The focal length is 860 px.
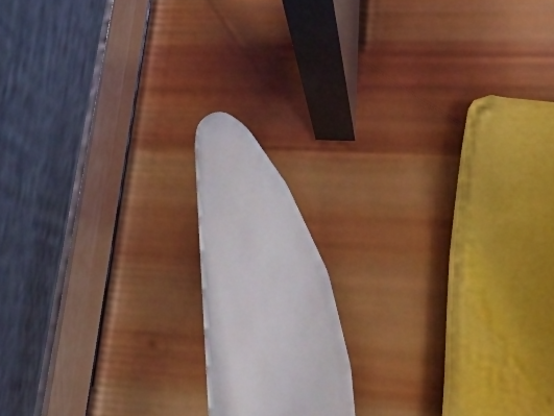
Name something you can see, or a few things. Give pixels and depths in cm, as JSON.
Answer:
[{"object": "knife", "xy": [261, 399], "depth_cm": 15.5}]

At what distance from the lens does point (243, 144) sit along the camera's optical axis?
0.551ft

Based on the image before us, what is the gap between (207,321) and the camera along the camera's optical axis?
159 mm

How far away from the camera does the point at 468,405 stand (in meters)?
0.186

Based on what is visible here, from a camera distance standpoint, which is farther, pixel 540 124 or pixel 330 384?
pixel 540 124

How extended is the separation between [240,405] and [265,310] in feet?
0.056

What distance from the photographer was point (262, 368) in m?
0.156

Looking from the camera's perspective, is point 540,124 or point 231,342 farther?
point 540,124

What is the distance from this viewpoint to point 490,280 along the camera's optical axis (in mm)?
192

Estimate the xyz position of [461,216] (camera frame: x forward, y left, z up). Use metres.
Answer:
(0.196, -0.042, -0.002)

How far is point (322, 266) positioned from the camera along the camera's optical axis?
16.1cm

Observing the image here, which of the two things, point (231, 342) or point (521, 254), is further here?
point (521, 254)

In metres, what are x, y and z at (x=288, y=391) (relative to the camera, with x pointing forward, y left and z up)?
(0.155, -0.002, -0.032)

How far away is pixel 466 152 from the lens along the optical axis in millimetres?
199

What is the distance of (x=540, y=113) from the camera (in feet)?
0.652
